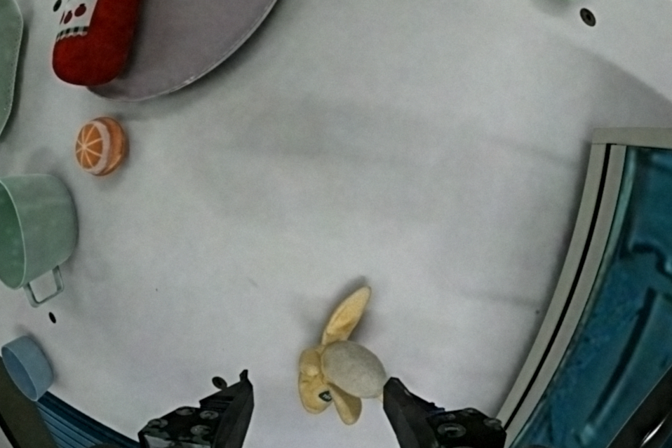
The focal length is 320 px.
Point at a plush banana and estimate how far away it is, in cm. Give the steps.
Position in the image: (322, 381)
Opposite edges: (298, 366), (373, 352)
Span in the image = √((373 − 298)² + (366 − 352)²) = 76 px
Physical span ≈ 5.9 cm
Depth = focal length × physical span ÷ span in the image = 320 × 5.9 ÷ 76 = 24.8 cm
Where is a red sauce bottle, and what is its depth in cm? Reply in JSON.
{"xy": [95, 34], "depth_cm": 17.2}
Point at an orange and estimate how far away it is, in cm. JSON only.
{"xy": [92, 156], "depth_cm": 23.6}
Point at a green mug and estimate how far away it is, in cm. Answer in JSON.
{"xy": [30, 221], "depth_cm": 23.0}
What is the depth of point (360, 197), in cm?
25.3
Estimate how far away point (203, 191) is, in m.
0.272
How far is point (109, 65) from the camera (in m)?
0.199
